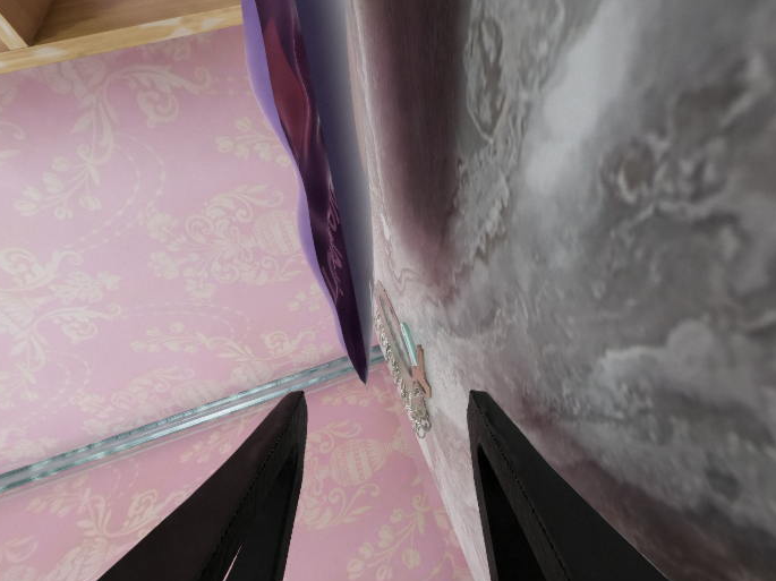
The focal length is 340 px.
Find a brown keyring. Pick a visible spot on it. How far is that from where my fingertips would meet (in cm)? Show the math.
Where the fingertips would meet: pixel (390, 403), depth ≈ 10.2 cm
Brown keyring: pixel (416, 386), depth ≈ 29.2 cm
Ahead = object depth - fingertip depth = 29.2 - 10.2 = 19.0 cm
Right of the fingertips ≈ 2.7 cm
Down from the fingertips ≈ 5.1 cm
Distance = sqrt(ahead^2 + right^2 + down^2) = sqrt(19.0^2 + 2.7^2 + 5.1^2) = 19.9 cm
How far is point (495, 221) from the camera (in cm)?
8.3
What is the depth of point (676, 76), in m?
0.04
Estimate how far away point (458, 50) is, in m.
0.08
